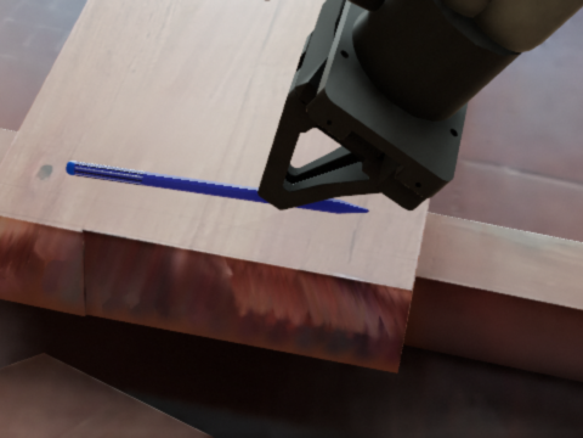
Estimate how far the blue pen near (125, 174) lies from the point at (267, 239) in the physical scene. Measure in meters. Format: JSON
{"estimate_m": 0.078}
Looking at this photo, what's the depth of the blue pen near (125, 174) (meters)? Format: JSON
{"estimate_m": 0.697}
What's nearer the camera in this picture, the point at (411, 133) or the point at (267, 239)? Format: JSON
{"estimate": "point at (411, 133)"}
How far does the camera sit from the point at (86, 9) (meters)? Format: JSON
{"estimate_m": 0.859}
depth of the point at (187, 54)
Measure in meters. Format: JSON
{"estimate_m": 0.834}
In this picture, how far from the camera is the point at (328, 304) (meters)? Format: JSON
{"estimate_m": 0.723}
